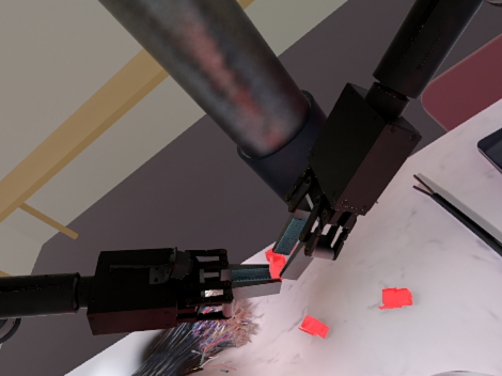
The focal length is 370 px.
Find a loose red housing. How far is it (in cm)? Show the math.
Position in the image: (390, 300)
Edges: (382, 299), (412, 296)
Size in pixels = √((412 - 382)² + (299 - 296)²) = 30 px
Real size ≈ 3.3 cm
Depth = focal length · real size / size in pixels = 370 · 3.3 / 30 = 40.7 cm
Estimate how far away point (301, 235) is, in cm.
40.1
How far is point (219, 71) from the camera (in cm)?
48.5
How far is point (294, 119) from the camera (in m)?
0.559
